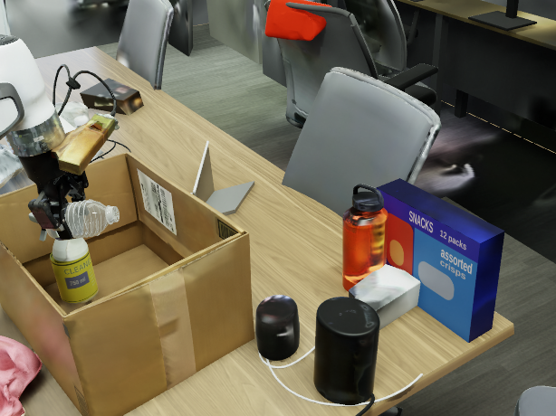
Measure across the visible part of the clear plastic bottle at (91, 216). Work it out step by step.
Real span ≈ 6.3 cm
Endpoints: (89, 199), (95, 235)
Span in pixels = sqrt((95 - 89)^2 + (235 - 199)^2) = 36 px
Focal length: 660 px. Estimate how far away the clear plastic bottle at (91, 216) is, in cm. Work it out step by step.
Distance from the camera = focal length * real span / span in pixels = 660 * 6.3 / 36 = 115.5 cm
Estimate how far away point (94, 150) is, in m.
1.044
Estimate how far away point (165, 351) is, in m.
1.192
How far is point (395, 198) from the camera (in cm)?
138.2
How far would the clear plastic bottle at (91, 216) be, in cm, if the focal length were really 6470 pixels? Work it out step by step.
Distance from the camera = focal length * real span / span in pixels = 6470 * 6.3 / 36 = 1132.2 cm
